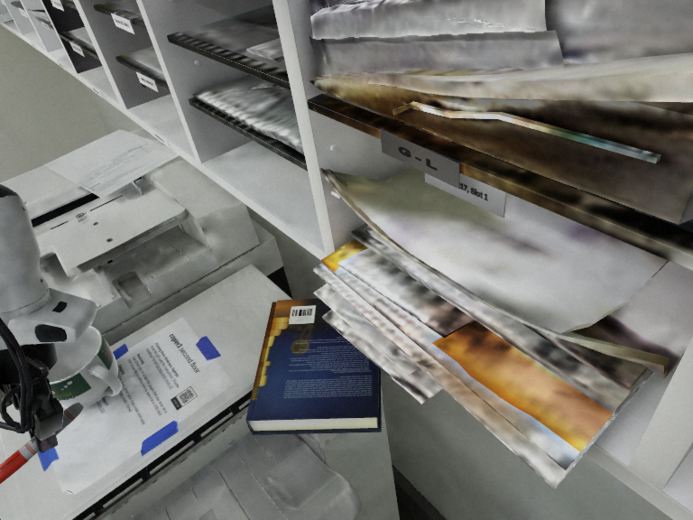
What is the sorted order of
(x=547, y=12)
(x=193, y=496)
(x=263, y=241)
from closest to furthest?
(x=547, y=12) → (x=193, y=496) → (x=263, y=241)

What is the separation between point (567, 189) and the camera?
7.89 inches

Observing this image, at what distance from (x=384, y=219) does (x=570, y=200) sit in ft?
0.42

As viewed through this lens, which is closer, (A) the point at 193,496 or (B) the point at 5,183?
(A) the point at 193,496

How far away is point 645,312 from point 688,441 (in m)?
0.08

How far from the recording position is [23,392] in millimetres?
447

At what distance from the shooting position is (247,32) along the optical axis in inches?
17.57

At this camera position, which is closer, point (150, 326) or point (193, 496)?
point (193, 496)

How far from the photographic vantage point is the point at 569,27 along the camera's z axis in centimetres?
17.1

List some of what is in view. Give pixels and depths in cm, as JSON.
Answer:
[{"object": "white paper", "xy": [154, 388], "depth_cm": 82.2}]

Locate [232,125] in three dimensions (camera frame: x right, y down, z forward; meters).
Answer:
(-0.104, -0.123, 0.447)

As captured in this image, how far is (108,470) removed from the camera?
71.9 cm

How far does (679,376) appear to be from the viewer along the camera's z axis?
19.2 centimetres

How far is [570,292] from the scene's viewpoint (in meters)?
0.26

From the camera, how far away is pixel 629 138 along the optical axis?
166 millimetres

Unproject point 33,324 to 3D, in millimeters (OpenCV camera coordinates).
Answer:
(-346, 71, 542)

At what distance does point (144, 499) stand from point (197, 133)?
1.913ft

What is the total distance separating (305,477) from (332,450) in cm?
8.9
